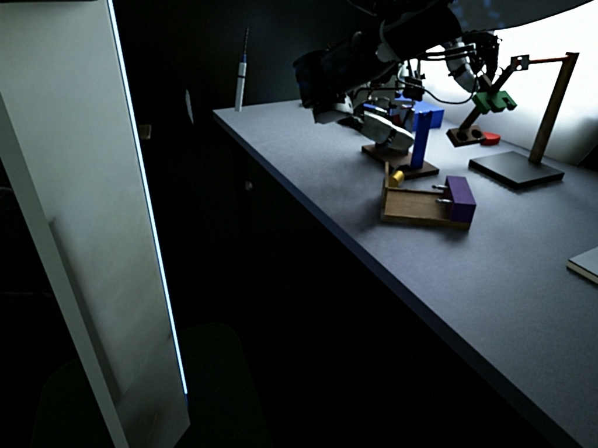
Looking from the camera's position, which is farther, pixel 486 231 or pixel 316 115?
pixel 486 231

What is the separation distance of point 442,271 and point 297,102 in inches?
36.35

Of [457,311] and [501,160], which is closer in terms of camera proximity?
[457,311]

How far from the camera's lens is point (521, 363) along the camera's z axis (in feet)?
1.340

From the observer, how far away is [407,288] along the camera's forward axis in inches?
20.13

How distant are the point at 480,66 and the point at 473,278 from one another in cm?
48.5

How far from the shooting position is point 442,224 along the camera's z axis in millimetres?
630

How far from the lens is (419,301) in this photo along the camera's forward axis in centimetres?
49.5

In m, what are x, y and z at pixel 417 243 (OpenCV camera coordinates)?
(0.185, 0.031, 0.596)

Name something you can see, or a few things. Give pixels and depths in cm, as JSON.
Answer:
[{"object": "tray", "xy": [397, 203], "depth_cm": 68.6}, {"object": "stand", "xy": [516, 164], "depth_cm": 81.3}, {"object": "yellow cylinder", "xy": [392, 179], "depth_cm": 74.3}]

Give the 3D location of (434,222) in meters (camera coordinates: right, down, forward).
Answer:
(0.225, -0.002, 0.631)

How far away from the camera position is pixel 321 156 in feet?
2.933

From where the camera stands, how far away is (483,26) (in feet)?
1.115

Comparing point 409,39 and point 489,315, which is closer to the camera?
point 409,39

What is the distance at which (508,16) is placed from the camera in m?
0.317

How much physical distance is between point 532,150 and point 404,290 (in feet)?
1.716

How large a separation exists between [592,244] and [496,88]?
0.327 meters

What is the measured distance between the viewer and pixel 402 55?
407 mm
